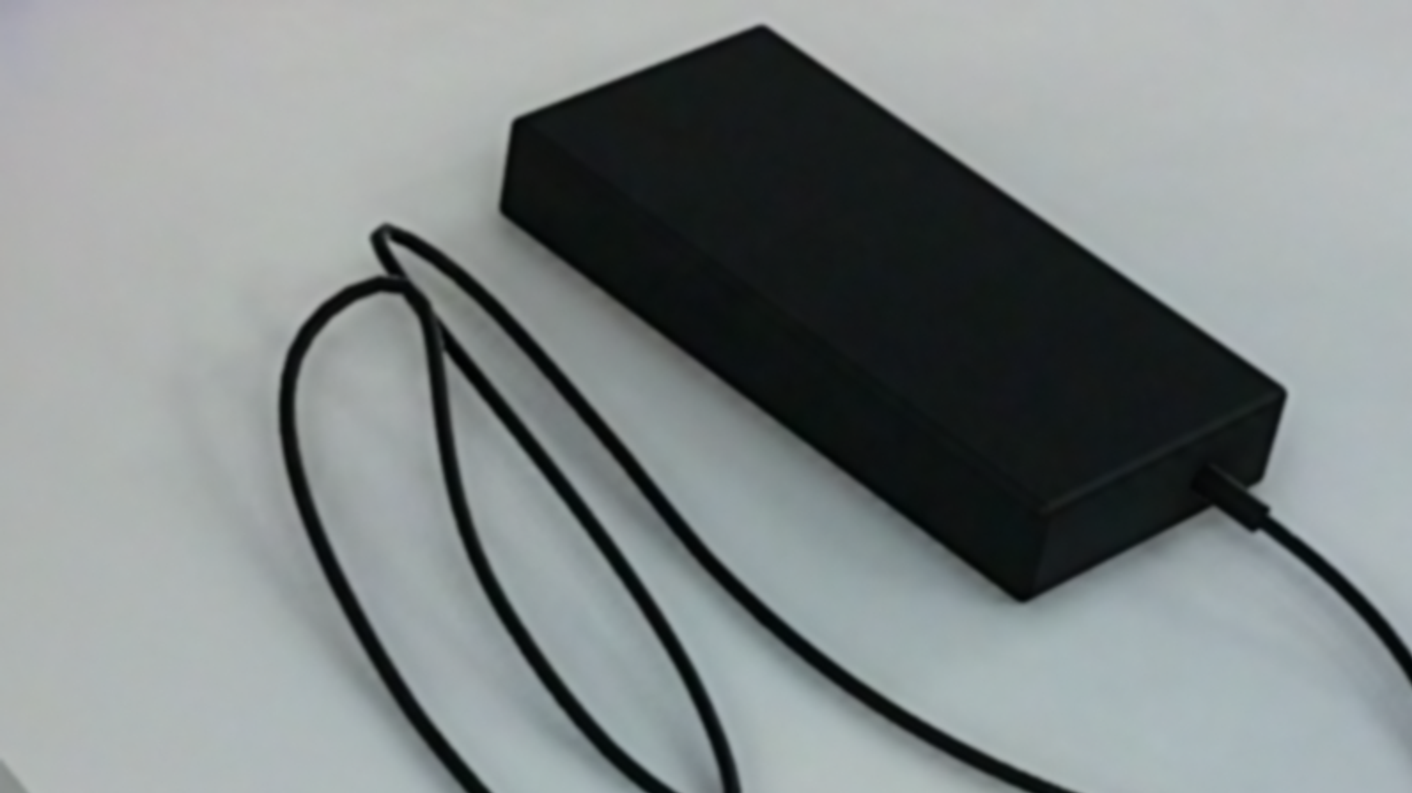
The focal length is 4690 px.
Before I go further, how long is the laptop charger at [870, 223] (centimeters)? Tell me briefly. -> Approximately 19.1 cm.
